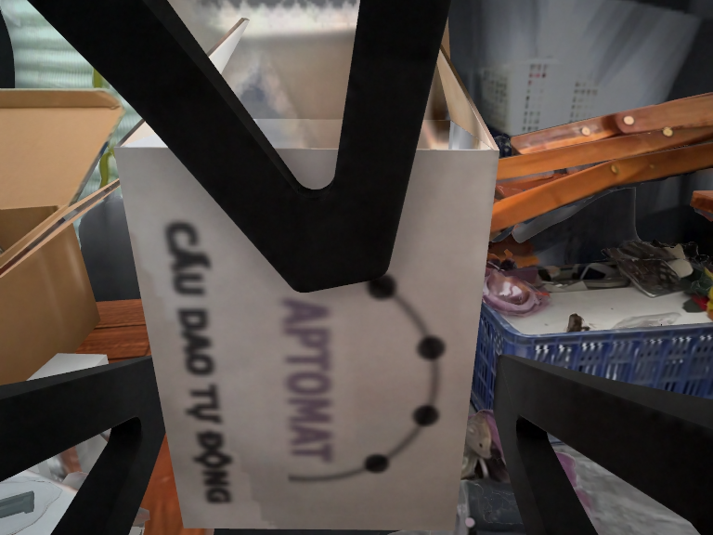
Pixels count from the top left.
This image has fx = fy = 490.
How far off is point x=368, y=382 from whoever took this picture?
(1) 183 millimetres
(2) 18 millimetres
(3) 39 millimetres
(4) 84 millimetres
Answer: 4
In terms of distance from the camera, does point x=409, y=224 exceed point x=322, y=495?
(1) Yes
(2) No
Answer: 2
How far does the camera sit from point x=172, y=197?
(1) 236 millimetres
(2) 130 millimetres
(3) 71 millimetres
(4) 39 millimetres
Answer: 3
